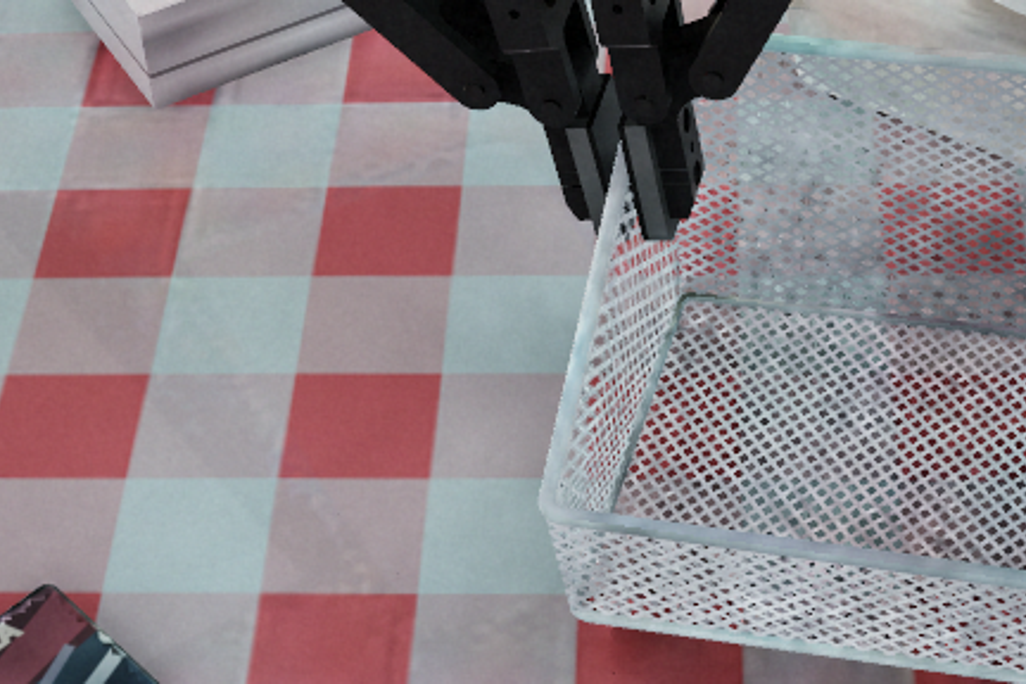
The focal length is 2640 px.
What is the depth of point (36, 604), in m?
0.650
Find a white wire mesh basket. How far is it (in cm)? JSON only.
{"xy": [685, 537], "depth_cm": 59.5}
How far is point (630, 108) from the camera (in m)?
0.616
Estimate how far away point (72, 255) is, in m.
0.769
